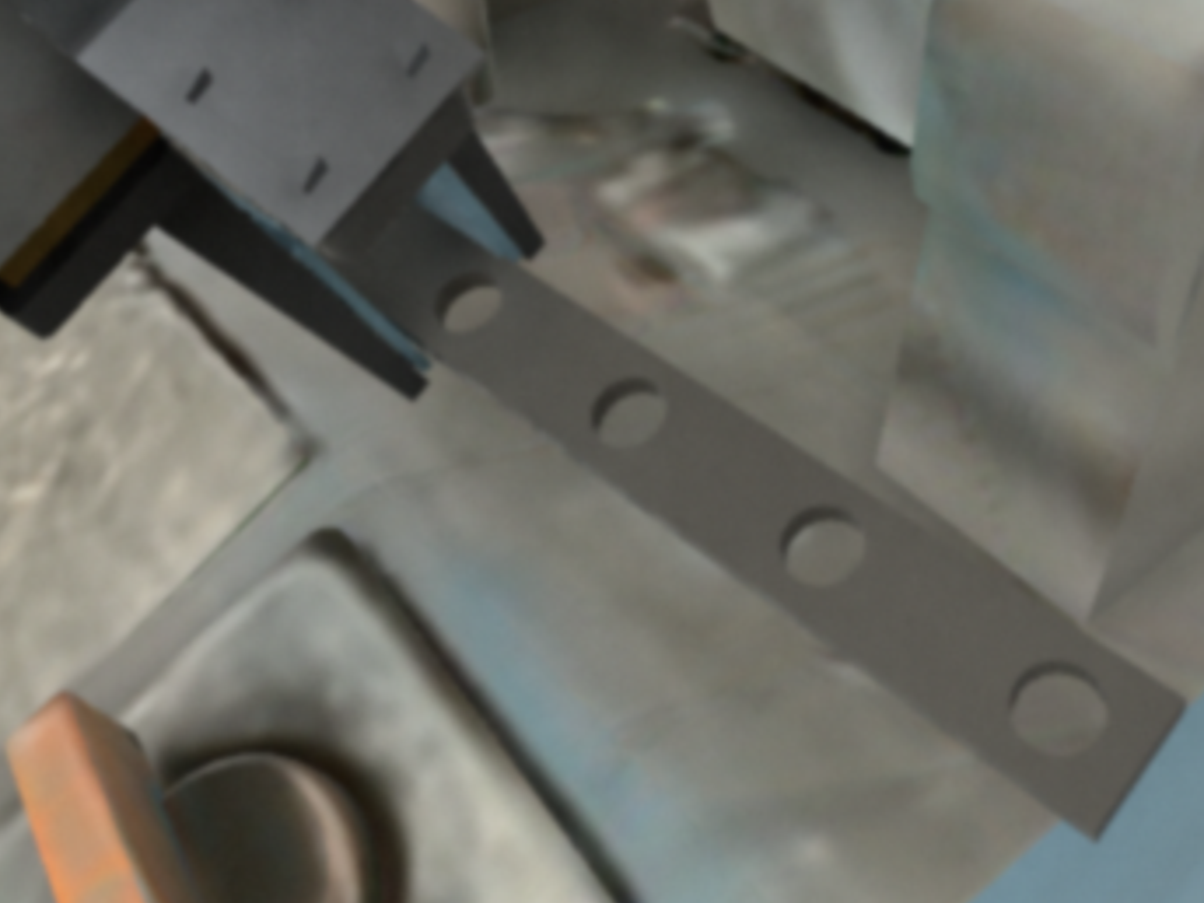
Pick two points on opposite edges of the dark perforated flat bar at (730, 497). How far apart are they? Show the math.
Real size ≈ 2.0 cm
Opposite edges: (696, 549), (775, 431)
Apparent size = √((775 - 696)² + (549 - 431)²) = 142 px
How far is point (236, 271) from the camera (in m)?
0.197
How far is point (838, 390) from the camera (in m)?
0.270
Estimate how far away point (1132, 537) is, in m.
0.222
